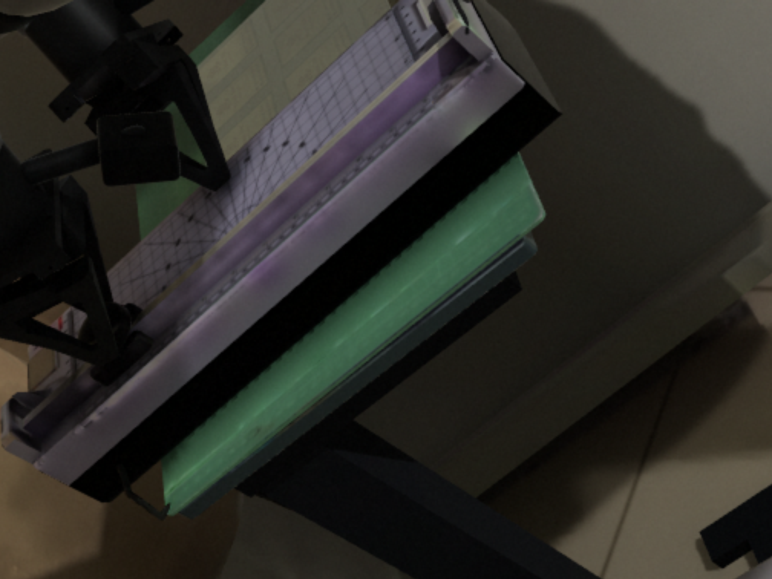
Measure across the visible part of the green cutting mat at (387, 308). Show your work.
Physical span ≈ 30.4 cm
Edge pixels: (165, 499), (532, 184)
Span in pixels = sqrt((532 - 165)^2 + (499 - 184)^2) = 484 px
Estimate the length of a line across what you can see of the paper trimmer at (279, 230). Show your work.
Physical span ≈ 39.9 cm
Edge pixels: (18, 456), (513, 29)
Span in pixels = sqrt((513 - 18)^2 + (456 - 29)^2) = 654 px
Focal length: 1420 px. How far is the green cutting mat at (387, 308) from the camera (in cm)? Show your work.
Distance from the camera = focal length * physical span / span in pixels = 1420 * 30.4 / 484 = 89.2 cm
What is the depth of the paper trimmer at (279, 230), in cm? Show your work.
Distance from the camera = focal length * physical span / span in pixels = 1420 * 39.9 / 654 = 86.6 cm
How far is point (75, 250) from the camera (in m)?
0.787
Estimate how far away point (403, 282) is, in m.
0.838
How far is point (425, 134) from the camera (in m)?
0.791
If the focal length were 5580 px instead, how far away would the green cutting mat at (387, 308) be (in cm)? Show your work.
Distance from the camera = focal length * physical span / span in pixels = 5580 * 30.4 / 484 = 350.5 cm
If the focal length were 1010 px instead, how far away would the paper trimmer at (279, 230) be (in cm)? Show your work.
Distance from the camera = focal length * physical span / span in pixels = 1010 * 39.9 / 654 = 61.6 cm
